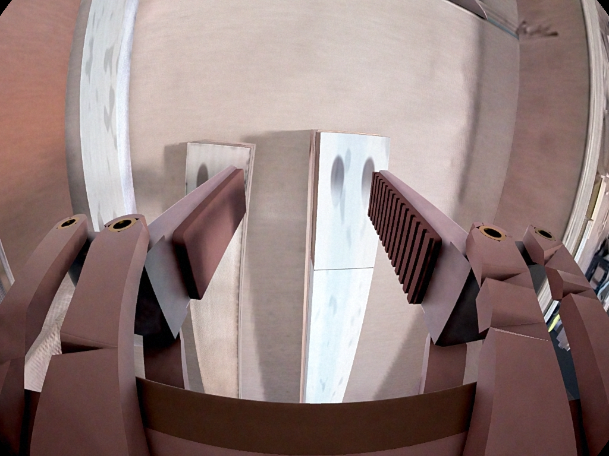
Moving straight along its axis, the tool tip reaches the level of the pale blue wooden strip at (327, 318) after 0.03 m.
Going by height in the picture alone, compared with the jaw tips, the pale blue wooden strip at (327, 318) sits lower.
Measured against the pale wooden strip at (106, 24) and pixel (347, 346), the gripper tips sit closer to pixel (347, 346).
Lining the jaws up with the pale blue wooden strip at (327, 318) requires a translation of 0.02 m to the right and 0.11 m down.
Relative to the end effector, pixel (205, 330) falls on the left.
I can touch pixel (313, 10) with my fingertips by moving 0.00 m to the right, 0.12 m up and 0.11 m forward.
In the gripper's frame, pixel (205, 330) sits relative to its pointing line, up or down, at 0.14 m down.
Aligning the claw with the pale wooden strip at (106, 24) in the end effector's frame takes 0.16 m to the left and 0.13 m up.
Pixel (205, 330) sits 0.21 m from the camera.
